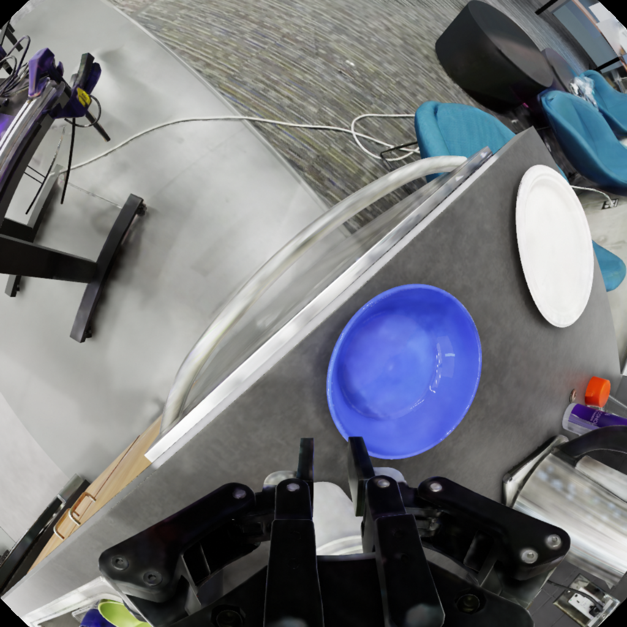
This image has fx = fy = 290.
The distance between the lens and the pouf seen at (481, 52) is 916 mm.
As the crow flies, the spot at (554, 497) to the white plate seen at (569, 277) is 314 mm.
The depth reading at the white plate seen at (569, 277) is 313 mm.
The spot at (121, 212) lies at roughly 871 mm from the camera.
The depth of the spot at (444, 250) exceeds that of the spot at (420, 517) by 179 mm.
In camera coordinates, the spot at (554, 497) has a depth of 236 mm.
